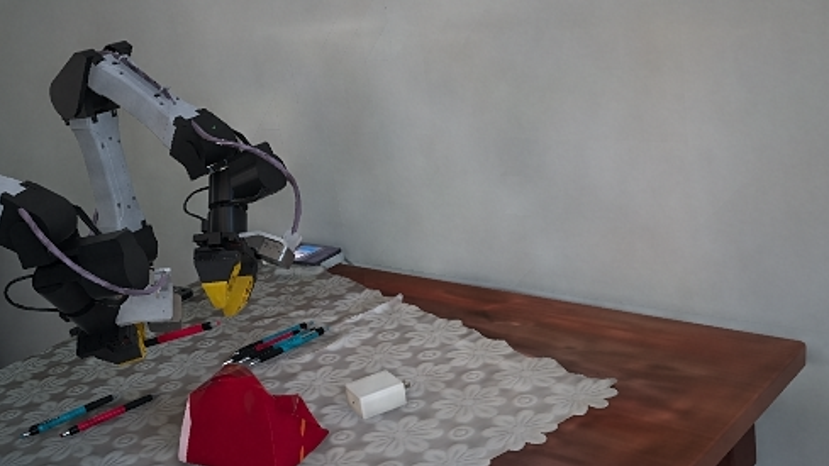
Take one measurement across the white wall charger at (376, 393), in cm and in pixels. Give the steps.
Actual size ≈ 8.1 cm
Edge pixels: (347, 404), (407, 383)
Size in the image = sqrt((407 - 347)^2 + (404 - 383)^2) = 64 px
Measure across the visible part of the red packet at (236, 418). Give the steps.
Actual size ≈ 16.7 cm
Edge pixels: (186, 408), (325, 437)
Size in the image = sqrt((325 - 186)^2 + (437 - 408)^2) = 142 px
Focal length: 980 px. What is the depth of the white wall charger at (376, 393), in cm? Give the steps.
Distance = focal length * actual size / size in the image = 980 * 8.1 / 64 = 124.0 cm
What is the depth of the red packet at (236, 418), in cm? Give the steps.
Distance = focal length * actual size / size in the image = 980 * 16.7 / 142 = 115.3 cm
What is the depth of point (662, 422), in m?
1.068
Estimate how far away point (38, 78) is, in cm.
223.9
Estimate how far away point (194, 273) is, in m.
2.083
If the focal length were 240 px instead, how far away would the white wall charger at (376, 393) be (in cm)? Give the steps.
Distance = focal length * actual size / size in the image = 240 * 8.1 / 64 = 30.4 cm
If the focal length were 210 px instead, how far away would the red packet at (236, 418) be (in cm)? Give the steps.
Distance = focal length * actual size / size in the image = 210 * 16.7 / 142 = 24.7 cm
